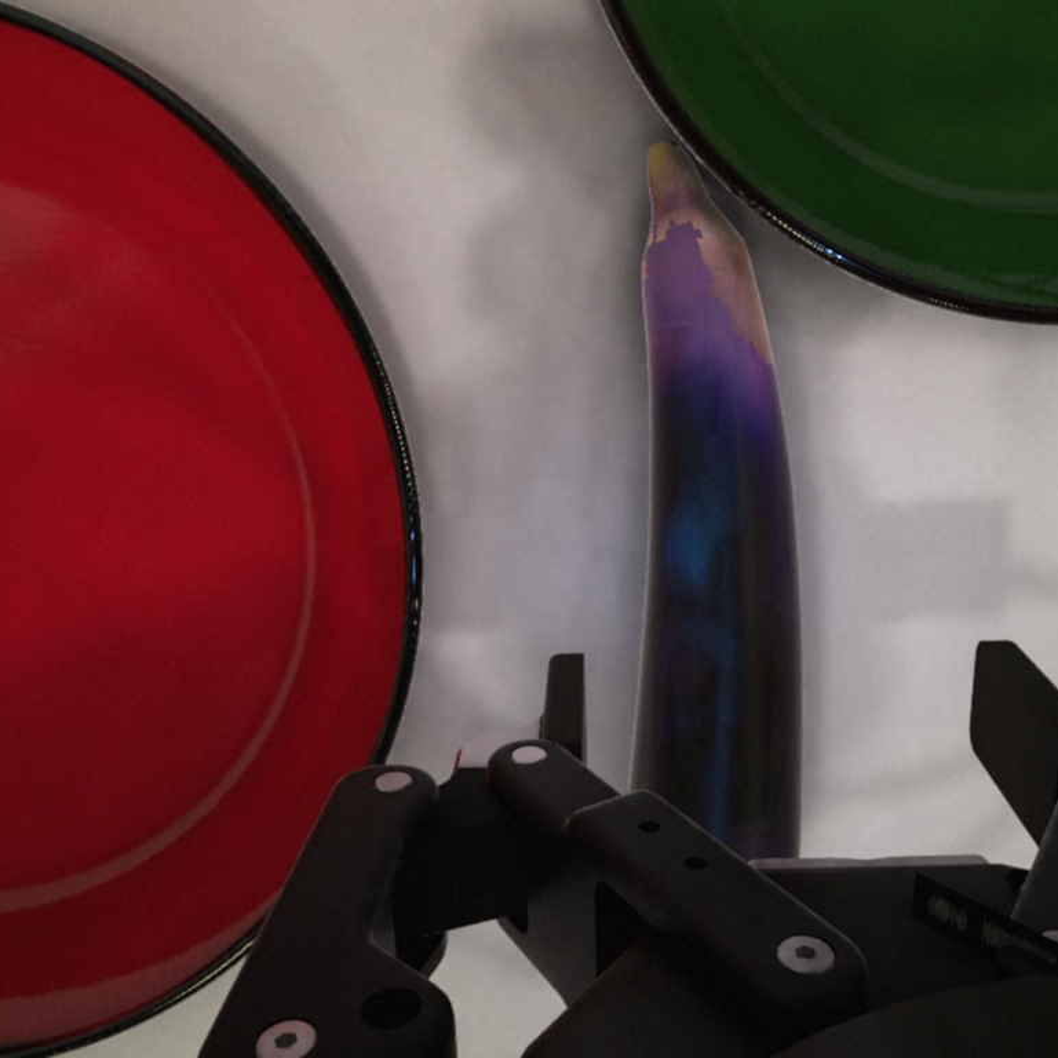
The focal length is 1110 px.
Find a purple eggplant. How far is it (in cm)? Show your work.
Location: (704, 533)
Edges: (648, 499), (794, 503)
Size in the image = √((794 − 648)² + (503 − 499)²) = 146 px
True size ≈ 3.3 cm
Depth = focal length × true size / size in the image = 1110 × 3.3 / 146 = 25.1 cm
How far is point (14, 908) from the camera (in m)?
0.28
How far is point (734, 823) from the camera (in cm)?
24.4
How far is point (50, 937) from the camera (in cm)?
27.5
